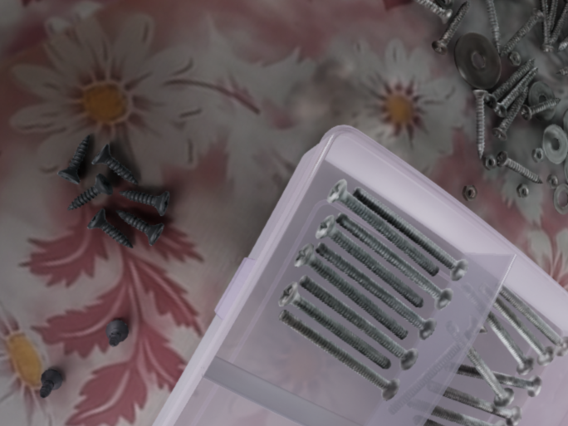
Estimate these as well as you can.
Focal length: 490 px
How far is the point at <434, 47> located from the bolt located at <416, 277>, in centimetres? around 9 cm
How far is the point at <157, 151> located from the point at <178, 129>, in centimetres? around 1 cm
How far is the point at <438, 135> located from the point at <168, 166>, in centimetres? around 10 cm
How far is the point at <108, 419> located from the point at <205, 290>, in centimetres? around 6 cm
